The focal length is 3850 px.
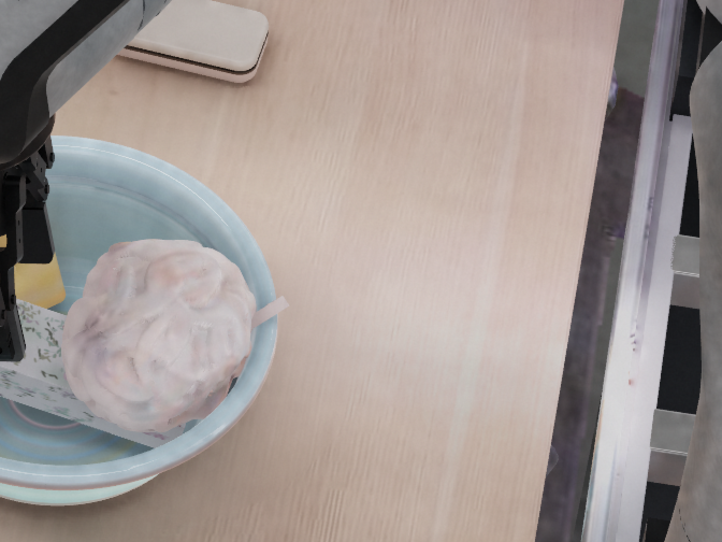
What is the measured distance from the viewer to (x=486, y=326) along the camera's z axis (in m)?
2.12

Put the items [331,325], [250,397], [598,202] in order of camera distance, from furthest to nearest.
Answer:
[598,202], [331,325], [250,397]

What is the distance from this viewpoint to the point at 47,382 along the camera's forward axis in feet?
6.58

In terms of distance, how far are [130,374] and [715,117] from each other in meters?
0.38

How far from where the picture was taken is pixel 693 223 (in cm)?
234.8

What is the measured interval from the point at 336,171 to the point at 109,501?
0.876ft

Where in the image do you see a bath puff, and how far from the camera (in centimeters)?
(175, 296), 195.9 centimeters

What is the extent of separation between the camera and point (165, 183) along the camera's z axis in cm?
206.7

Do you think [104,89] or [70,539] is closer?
[70,539]

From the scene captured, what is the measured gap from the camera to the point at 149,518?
2.02m

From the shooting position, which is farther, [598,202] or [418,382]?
[598,202]

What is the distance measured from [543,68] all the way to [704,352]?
50.5 centimetres

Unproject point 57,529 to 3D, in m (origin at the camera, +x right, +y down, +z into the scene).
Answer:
(-0.158, 0.134, 2.006)

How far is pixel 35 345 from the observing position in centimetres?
202.1

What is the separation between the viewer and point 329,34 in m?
2.25

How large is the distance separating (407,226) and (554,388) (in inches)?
5.38

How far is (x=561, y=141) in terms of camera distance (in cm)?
220.9

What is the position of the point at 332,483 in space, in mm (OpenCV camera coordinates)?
(-15, 112, 2039)
